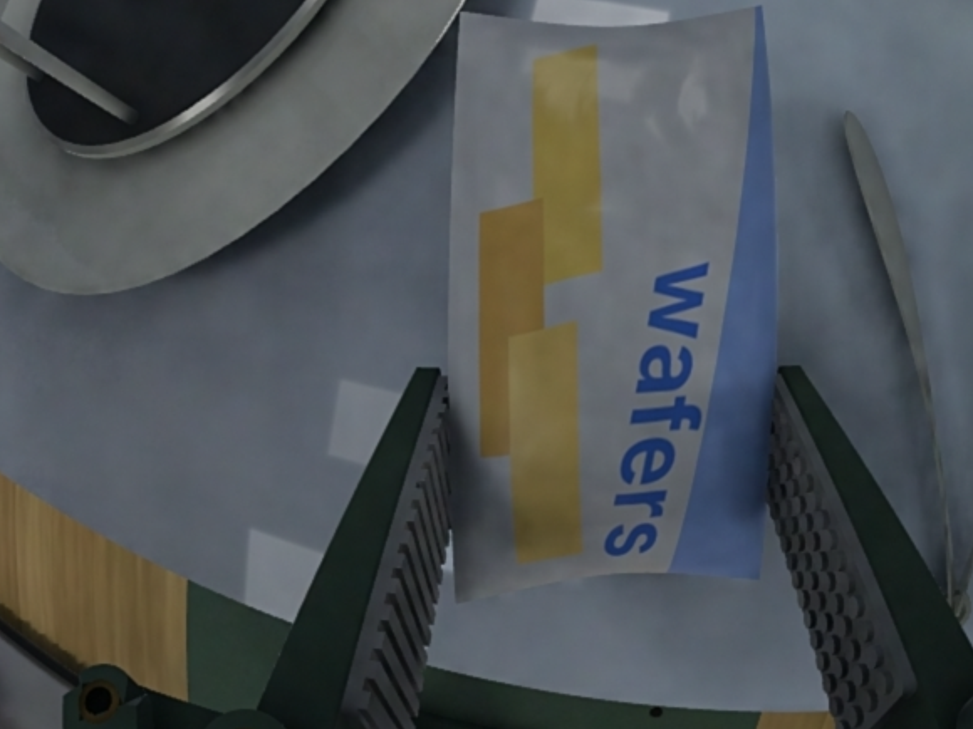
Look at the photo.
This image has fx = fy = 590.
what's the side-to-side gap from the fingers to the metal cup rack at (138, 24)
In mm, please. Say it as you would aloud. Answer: One hundred seventy-two millimetres to the left.
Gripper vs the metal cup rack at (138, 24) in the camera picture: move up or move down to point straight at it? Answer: Up.
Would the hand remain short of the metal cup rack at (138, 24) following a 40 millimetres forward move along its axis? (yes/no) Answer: Yes.
